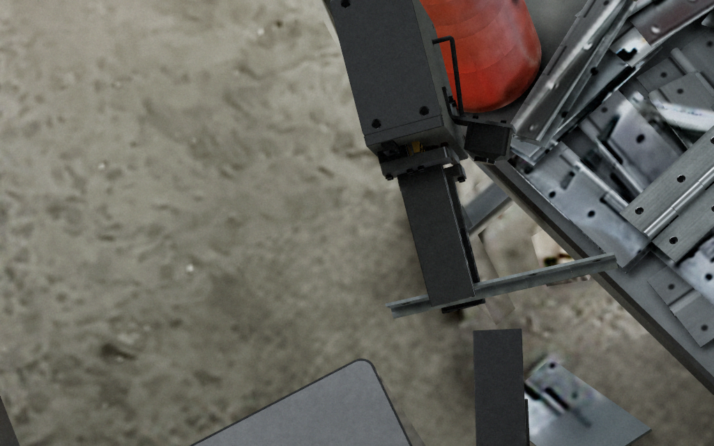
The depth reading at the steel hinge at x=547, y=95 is 194 cm.
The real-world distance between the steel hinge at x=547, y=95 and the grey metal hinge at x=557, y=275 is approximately 41 cm.
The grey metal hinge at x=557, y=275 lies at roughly 155 cm from the camera.
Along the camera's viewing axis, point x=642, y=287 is 190 cm out.
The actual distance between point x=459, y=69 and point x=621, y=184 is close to 14 cm.
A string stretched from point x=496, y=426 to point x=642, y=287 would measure 50 cm.
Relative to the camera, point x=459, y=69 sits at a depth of 193 cm.
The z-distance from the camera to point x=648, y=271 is 190 cm.
